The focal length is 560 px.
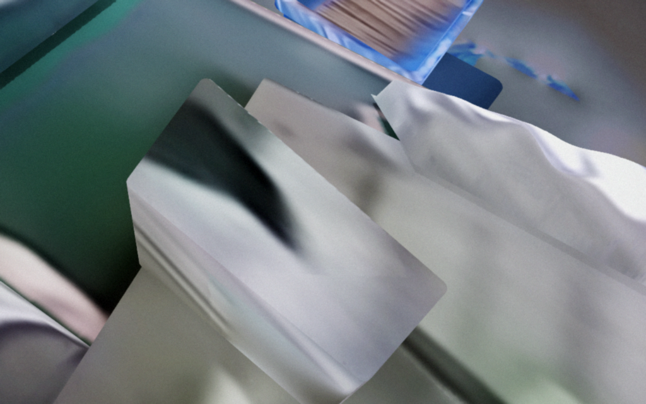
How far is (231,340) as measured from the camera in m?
0.24

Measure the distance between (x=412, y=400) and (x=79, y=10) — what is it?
0.28 metres

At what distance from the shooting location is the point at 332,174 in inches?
11.81

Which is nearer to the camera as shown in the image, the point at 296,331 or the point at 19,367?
the point at 296,331

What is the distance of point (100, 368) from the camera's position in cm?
22.6

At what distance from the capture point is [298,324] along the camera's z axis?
183 millimetres

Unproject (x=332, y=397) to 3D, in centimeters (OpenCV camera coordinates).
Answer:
(0.4, 7.2, 20.5)

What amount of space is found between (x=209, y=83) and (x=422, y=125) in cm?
12.9

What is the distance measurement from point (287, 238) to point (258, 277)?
0.02 meters

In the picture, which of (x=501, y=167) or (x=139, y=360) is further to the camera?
(x=501, y=167)

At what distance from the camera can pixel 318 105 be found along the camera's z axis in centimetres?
32.3

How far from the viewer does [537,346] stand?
27.4 centimetres

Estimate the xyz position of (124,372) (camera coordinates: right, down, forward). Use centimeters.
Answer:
(-8.1, 6.9, 22.8)

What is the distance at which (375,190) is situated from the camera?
0.30 meters

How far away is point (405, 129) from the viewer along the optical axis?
317mm

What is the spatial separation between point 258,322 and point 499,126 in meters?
0.18

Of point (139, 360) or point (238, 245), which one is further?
point (139, 360)
